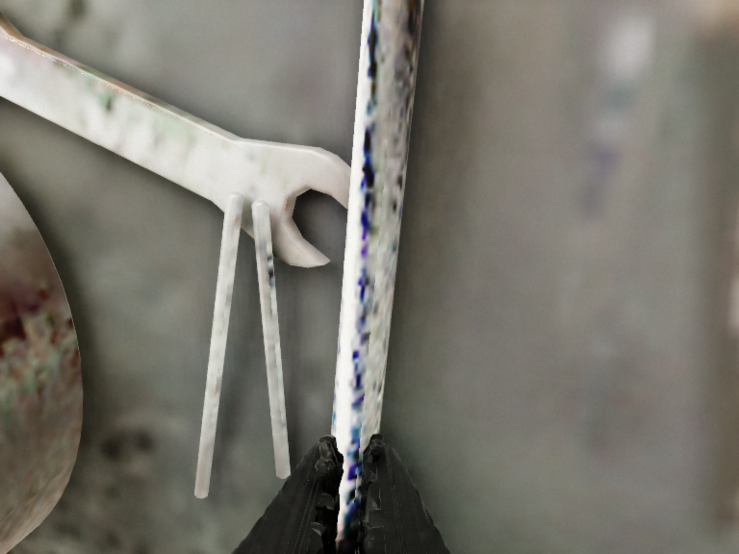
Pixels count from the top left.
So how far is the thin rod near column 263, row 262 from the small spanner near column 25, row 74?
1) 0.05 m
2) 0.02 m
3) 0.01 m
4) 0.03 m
1
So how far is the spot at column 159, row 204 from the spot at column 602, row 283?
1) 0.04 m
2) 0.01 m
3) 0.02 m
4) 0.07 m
4
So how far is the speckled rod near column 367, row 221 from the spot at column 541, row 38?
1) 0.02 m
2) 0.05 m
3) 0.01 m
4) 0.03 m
4
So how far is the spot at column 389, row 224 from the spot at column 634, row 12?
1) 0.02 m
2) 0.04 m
2
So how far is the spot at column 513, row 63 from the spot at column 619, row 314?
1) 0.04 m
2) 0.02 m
1
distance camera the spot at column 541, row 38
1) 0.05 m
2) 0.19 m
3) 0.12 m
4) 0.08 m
4
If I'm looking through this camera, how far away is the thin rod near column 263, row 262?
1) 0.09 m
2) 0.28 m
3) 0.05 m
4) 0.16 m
1
